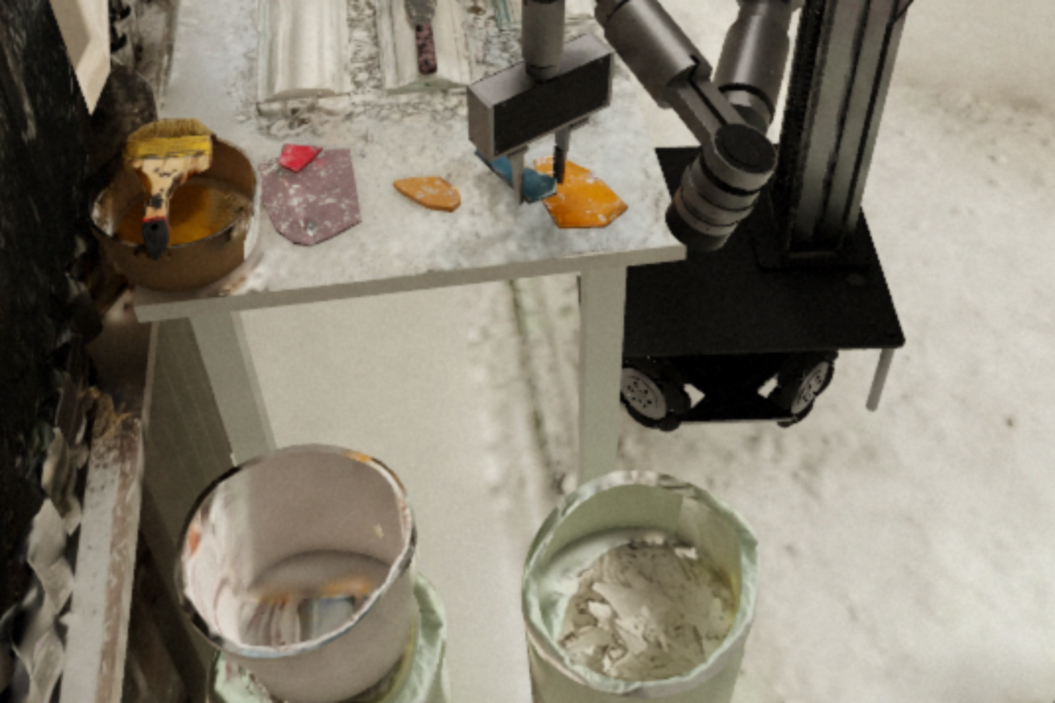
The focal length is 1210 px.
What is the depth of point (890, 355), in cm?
194.8
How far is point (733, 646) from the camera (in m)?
1.39
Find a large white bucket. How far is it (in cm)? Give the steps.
Pixel: (300, 530)
Opposite edges: (277, 696), (313, 443)
Size in the image = sqrt((313 - 277)^2 + (696 - 443)^2) = 256 px
Actual size: about 30.7 cm
Depth = focal length * actual size / size in the image = 1210 * 30.7 / 256 = 145.1 cm
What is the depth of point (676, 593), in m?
1.55
